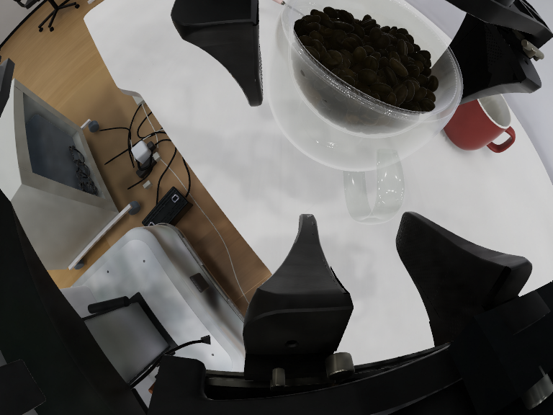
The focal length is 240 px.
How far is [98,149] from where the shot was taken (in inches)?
41.58

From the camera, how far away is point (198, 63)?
30.5 cm

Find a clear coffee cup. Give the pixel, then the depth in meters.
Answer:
(340,118), 0.081 meters

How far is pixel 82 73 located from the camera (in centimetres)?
115.0

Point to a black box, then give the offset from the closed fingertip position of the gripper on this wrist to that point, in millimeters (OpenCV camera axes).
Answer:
(178, 206), offset (-442, -14, 819)

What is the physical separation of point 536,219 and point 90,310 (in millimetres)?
1066

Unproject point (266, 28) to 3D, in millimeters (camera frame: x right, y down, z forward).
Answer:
(-17, -289, 319)

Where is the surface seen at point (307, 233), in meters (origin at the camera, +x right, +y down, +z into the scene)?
(0.012, 0.010, 0.091)

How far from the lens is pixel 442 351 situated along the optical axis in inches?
1.26

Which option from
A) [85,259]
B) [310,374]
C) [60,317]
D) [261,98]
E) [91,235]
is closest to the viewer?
[310,374]

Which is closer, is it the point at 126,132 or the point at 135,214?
the point at 135,214

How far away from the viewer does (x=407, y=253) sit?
110mm

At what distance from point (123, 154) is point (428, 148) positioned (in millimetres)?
1267

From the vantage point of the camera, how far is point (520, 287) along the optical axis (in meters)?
0.05

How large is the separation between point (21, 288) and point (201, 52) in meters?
0.40

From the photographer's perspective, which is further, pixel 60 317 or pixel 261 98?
pixel 60 317

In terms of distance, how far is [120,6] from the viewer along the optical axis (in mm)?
340

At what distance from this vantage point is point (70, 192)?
619 mm

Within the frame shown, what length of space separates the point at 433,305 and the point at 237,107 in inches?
11.56
